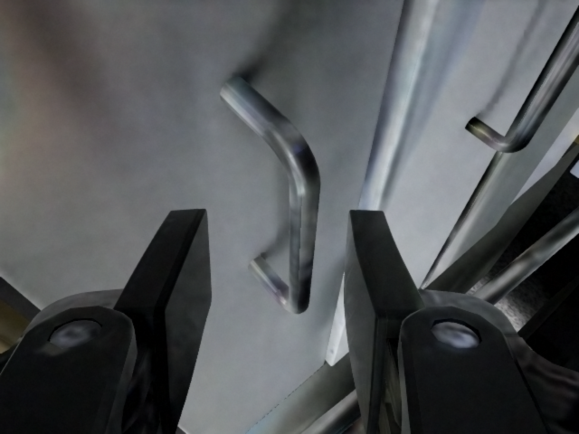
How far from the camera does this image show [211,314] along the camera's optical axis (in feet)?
0.72

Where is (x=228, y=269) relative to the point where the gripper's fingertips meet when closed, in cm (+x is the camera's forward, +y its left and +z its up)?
(10.2, 2.3, -1.5)

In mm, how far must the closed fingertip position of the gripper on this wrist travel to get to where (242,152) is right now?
60

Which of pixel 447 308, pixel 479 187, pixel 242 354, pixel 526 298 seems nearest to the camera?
pixel 447 308

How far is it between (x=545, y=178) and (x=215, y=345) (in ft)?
2.60

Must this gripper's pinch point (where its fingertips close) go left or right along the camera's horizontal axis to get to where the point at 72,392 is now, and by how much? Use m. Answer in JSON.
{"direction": "left", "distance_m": 0.017}

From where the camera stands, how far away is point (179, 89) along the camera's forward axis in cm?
11.5

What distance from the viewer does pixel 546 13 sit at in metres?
0.22

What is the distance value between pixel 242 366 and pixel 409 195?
0.15 metres

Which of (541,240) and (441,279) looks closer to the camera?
(541,240)

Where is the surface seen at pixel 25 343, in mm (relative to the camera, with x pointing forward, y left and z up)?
(50, 27, -13)

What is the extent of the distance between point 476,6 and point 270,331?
21.1cm

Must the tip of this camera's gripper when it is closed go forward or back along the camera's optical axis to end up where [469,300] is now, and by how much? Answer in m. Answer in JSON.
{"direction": "back", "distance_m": 0.030}

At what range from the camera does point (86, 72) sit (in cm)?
9.6

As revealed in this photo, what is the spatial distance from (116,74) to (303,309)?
0.386 feet

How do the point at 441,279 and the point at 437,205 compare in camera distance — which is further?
the point at 441,279

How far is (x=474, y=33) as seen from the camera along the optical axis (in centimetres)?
18.6

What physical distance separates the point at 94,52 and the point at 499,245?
112.3 centimetres

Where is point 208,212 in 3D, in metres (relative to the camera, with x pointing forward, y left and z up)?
(0.160, 0.027, 0.001)

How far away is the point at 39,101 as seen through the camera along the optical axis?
3.67 inches

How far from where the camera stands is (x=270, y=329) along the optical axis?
29.6 cm

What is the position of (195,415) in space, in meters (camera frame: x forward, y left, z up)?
(0.314, 0.062, -0.131)

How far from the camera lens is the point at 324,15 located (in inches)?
5.21

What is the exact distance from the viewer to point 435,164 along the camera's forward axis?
26.8cm

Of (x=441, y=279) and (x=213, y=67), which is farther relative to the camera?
(x=441, y=279)

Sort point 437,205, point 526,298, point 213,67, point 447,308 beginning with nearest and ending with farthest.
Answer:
point 447,308 → point 213,67 → point 437,205 → point 526,298
